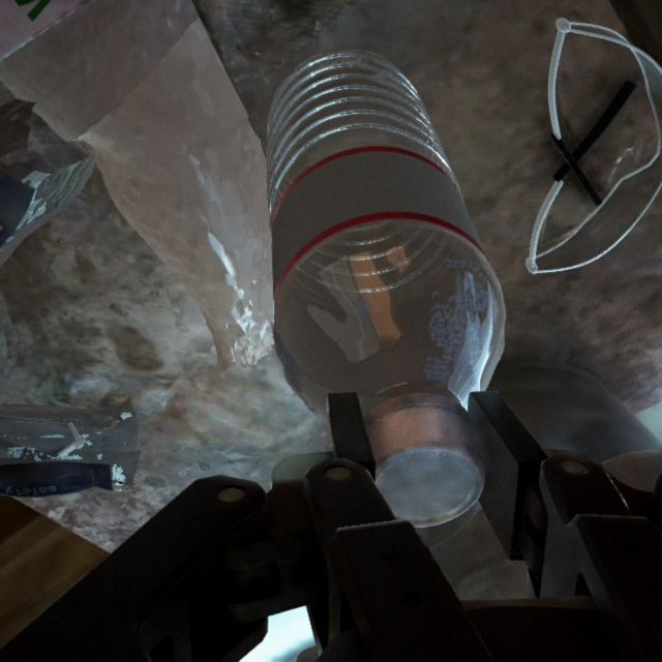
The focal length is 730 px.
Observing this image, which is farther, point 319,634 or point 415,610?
point 319,634

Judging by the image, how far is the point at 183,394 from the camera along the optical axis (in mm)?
515

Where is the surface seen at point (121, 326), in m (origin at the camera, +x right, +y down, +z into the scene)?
(-0.138, -0.003, 0.477)

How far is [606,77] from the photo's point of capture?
1.295ft

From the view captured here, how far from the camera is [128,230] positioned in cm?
43.5

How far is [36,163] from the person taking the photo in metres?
0.408

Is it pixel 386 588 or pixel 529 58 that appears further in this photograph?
pixel 529 58

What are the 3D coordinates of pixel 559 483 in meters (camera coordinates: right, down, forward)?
(0.038, 0.026, 0.122)

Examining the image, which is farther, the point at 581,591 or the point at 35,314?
the point at 35,314

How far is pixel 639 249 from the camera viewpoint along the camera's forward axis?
0.462 m

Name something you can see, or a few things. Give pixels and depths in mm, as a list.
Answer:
- eyeglasses (645,178): 405 mm
- clear water bottle (340,249): 177 mm

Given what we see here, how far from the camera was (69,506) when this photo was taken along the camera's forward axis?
57.9 centimetres

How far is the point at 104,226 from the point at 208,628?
0.352 meters

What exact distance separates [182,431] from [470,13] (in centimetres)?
34.1

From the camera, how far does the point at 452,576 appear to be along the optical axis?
0.354 meters

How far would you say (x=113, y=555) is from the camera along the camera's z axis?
10.1cm

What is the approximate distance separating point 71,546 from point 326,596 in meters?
1.351

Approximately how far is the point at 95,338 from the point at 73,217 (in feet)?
0.295
